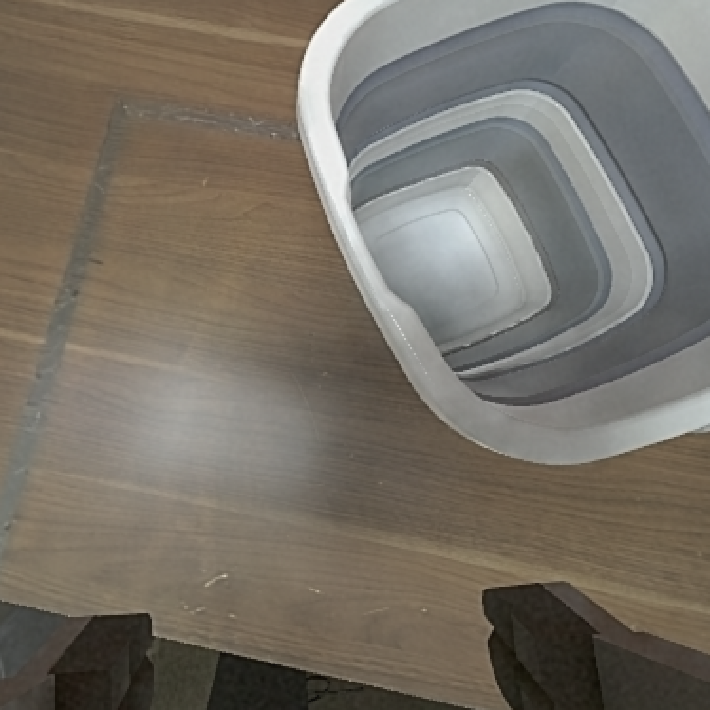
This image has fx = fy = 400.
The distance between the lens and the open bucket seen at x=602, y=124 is 28 centimetres.
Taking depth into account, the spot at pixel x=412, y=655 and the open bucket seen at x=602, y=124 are 42 centimetres apart.
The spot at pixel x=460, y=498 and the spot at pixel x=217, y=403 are 23 centimetres apart.
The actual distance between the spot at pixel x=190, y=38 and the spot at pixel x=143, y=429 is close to 39 centimetres.
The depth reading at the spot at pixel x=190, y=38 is 35 centimetres.
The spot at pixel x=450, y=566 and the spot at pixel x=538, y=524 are 8 centimetres apart.
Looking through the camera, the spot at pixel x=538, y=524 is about 39 centimetres away.
